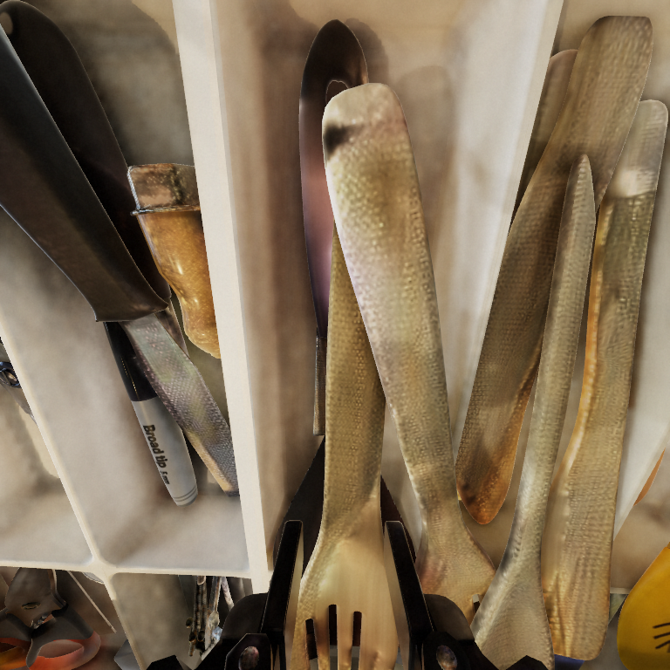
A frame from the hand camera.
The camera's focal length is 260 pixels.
Prompt: Can you tell me the distance from the gripper's fingers to the wooden cooking spoon @ (497, 617), in inches? Format: JSON
Response: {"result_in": 4.1}

Prompt: To aim at point (319, 7), where should the TCP go, across and up or down, in inches? Format: JSON Count right and up as positive.
Response: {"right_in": -0.3, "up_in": 8.2}

Prompt: Robot: what's my move to point (324, 11) in my own frame, on all axes, in inches? Format: JSON Count right and up and forward as positive.
Response: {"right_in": -0.3, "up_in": 8.2, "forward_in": 0.6}

Prompt: On which side, left or right, of the fingers is the wooden turner @ (573, 519)? Format: JSON
Response: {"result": "right"}

Prompt: What distance lies between point (35, 516) and the tips of the gripper, in inches? Format: JSON
Response: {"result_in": 8.5}

